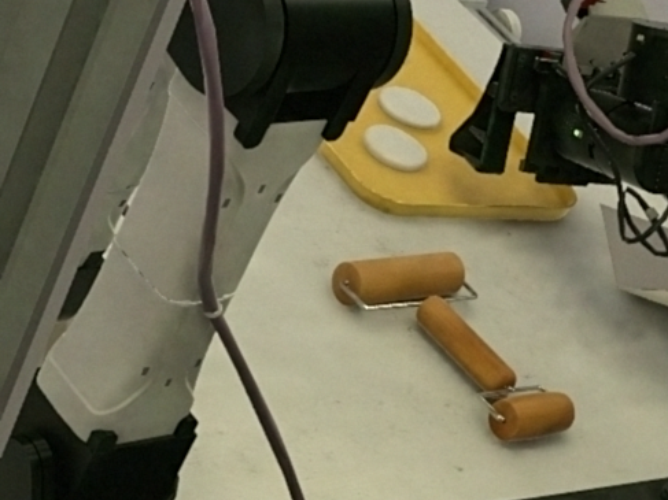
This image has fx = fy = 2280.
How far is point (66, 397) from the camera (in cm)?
108.9
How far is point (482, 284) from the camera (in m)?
1.70
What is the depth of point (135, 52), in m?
0.58
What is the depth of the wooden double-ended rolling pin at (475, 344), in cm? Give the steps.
True size: about 18.3 cm
Opposite edges: (375, 259), (570, 426)
Apparent size = sqrt((570 - 375)^2 + (426 - 259)^2) = 257 px
Depth = focal length * true size / apparent size = 2280 * 18.3 / 257 = 162.4 cm
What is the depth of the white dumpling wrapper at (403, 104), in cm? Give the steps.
True size: about 5.4 cm
Opposite edges: (380, 93), (438, 122)
Apparent size = sqrt((438 - 380)^2 + (122 - 93)^2) = 65 px
Depth = focal length * true size / apparent size = 2280 * 5.4 / 65 = 189.4 cm
